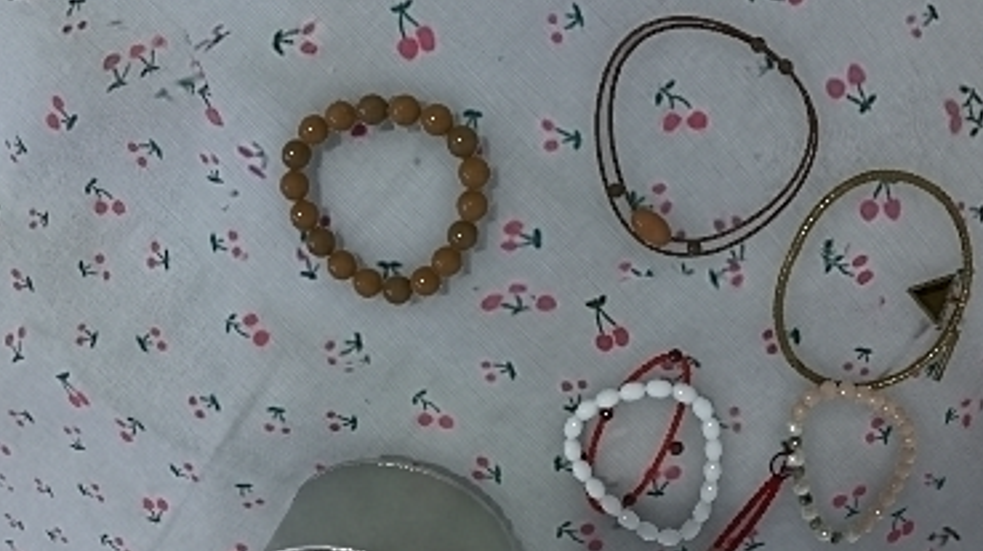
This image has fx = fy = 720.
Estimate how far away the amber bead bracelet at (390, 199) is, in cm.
24.4
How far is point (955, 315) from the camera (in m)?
0.205
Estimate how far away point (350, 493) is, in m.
0.249
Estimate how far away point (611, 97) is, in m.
0.218
